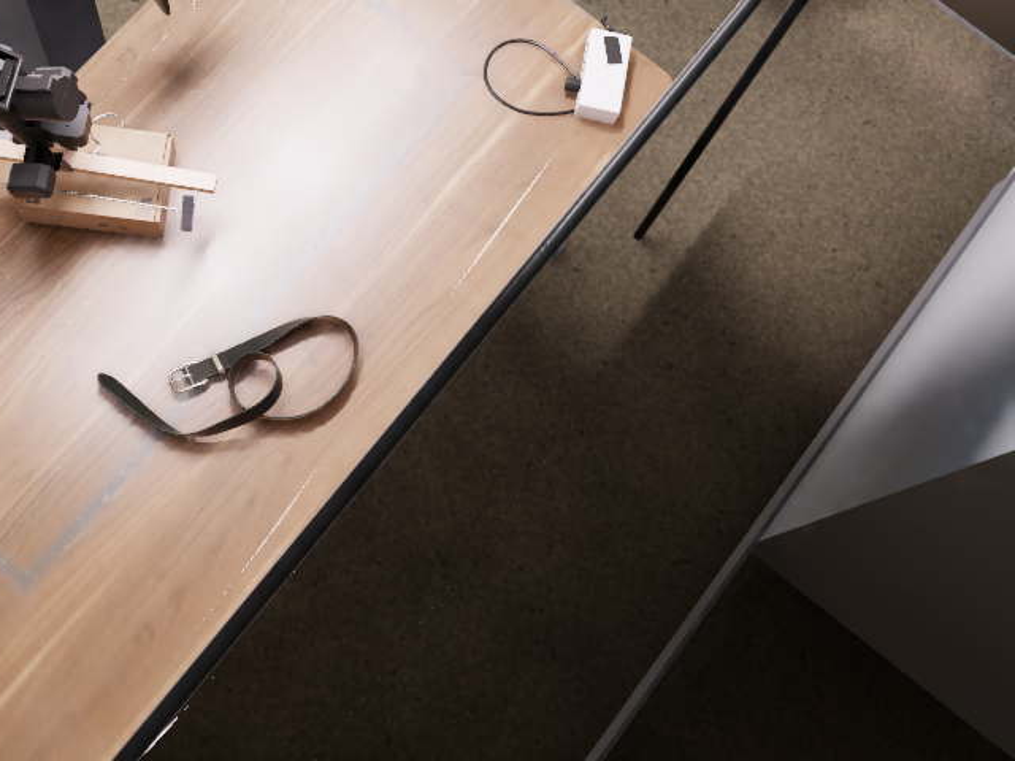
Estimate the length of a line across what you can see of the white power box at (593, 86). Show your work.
True size ≈ 14.4 cm
Edges: (587, 118), (606, 32)
Size in the image = √((606 - 587)² + (118 - 32)²) = 88 px
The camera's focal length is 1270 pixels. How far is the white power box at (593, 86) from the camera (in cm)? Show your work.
Depth = focal length · true size / size in the image = 1270 · 14.4 / 88 = 207.8 cm
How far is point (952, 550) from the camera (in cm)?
211.3
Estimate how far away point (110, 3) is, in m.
2.944
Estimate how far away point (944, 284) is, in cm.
283.2
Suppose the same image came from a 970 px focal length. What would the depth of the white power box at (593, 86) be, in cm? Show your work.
Depth = focal length · true size / size in the image = 970 · 14.4 / 88 = 158.7 cm
